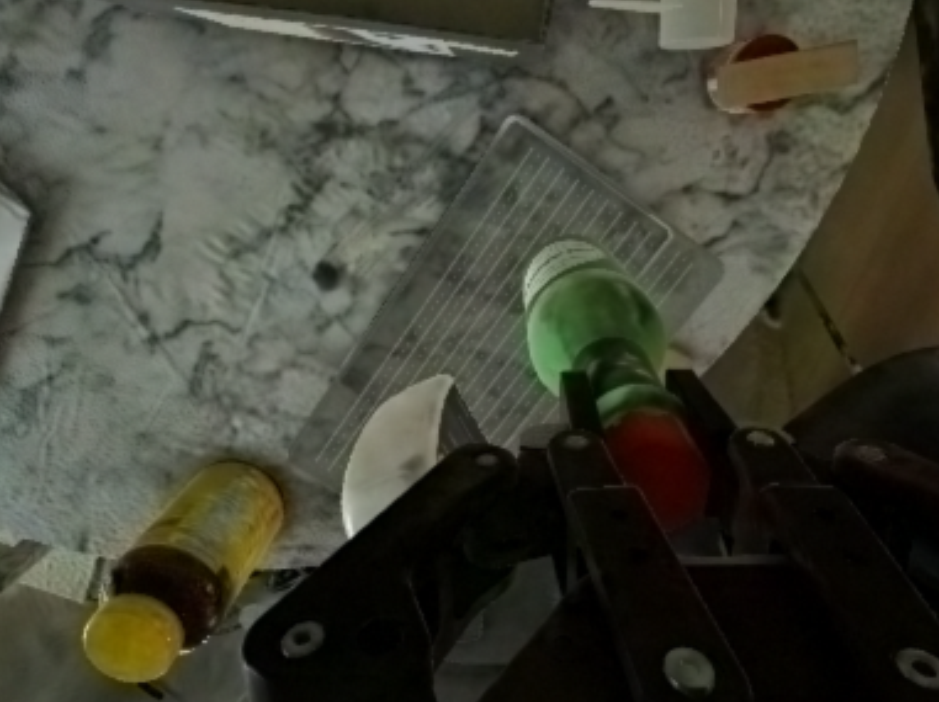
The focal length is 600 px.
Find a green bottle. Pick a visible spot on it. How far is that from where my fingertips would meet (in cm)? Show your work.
Where the fingertips would meet: pixel (624, 402), depth ≈ 16.6 cm
Green bottle: pixel (573, 279), depth ≈ 21.2 cm
Forward = object depth − fingertip depth = 21.2 − 16.6 = 4.6 cm
Right of the fingertips ≈ -0.8 cm
Down from the fingertips ≈ -3.6 cm
Total distance = √(forward² + right² + down²) = √(4.6² + (-0.8)² + (-3.6)²) = 5.9 cm
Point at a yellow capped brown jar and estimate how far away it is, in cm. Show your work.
Position in the image: (210, 555)
Edges: (152, 519), (248, 578)
Size in pixels = √((248 − 152)² + (578 − 519)²) = 113 px
Real size ≈ 7.9 cm
Depth = focal length × real size / size in pixels = 600 × 7.9 / 113 = 41.9 cm
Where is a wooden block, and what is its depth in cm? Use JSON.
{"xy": [804, 62], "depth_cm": 34.4}
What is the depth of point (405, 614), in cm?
7.8
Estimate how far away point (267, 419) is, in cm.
49.4
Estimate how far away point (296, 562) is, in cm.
53.1
